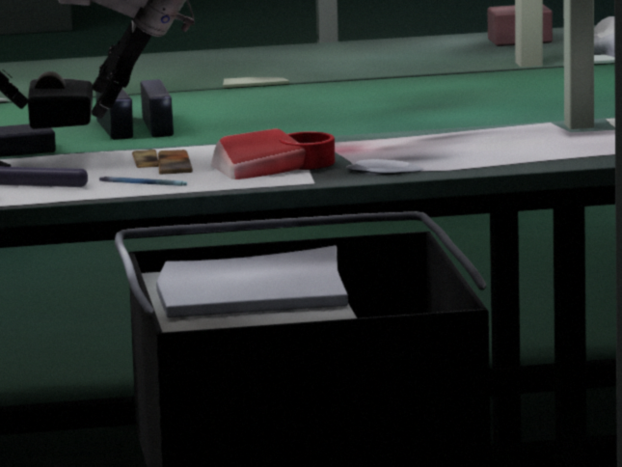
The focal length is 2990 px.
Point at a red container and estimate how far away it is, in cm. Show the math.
Position in the image: (292, 150)
Edges: (211, 160), (334, 143)
Size in the image = sqrt((334 - 211)**2 + (160 - 143)**2) = 124 px
Actual size ~ 18.1 cm
Distance = focal length * actual size / size in the image = 2990 * 18.1 / 124 = 436.4 cm
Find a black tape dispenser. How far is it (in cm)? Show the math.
Position in the image: (43, 108)
Edges: (27, 100), (92, 100)
Size in the image = 92 - 27 = 65 px
Actual size ~ 9.3 cm
Distance = focal length * actual size / size in the image = 2990 * 9.3 / 65 = 427.8 cm
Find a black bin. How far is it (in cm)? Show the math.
Position in the image: (243, 379)
Edges: (132, 344), (488, 338)
Size in the image = sqrt((488 - 132)**2 + (344 - 338)**2) = 356 px
Actual size ~ 49.3 cm
Distance = focal length * actual size / size in the image = 2990 * 49.3 / 356 = 414.1 cm
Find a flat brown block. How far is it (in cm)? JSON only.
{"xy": [175, 165], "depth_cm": 431.3}
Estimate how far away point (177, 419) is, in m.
3.815
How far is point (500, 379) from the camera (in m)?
5.022
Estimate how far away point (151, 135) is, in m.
4.537
